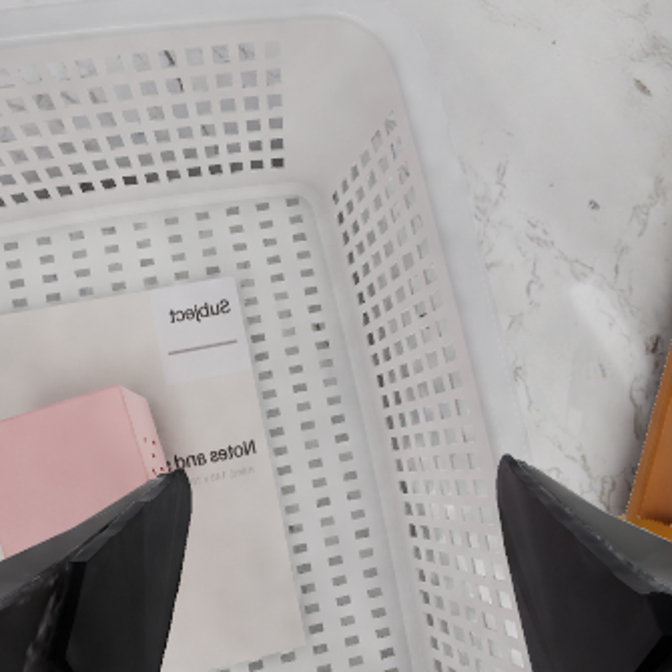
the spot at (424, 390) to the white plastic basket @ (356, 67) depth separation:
6.8 cm
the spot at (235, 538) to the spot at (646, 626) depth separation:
23.7 cm
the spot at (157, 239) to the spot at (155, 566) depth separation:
21.4 cm
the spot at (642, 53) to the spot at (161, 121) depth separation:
10.3 cm
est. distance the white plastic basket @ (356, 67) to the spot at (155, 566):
21.7 cm
